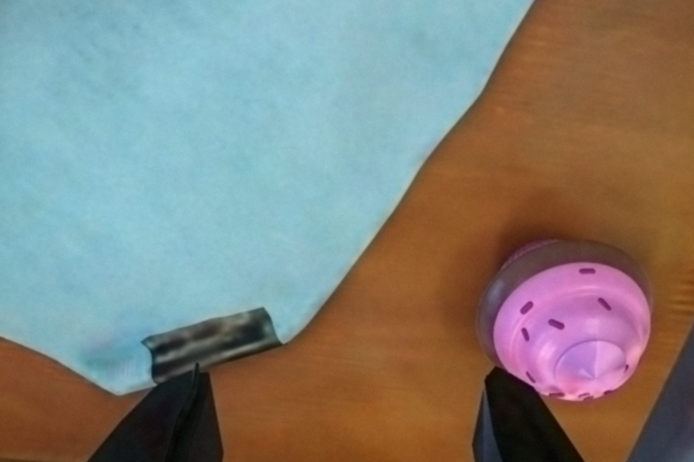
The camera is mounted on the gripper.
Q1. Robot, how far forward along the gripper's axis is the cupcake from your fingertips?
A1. 38 millimeters

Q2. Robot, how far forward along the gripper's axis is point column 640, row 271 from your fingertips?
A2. 57 millimeters

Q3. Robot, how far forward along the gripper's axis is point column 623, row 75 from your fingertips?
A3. 83 millimeters

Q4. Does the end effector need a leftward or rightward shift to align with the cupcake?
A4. Right

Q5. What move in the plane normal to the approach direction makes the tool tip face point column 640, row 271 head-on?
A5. Right by 84 millimeters / up by 1 millimeter

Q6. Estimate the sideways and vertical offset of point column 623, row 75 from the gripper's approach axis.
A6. Right by 79 millimeters / up by 51 millimeters

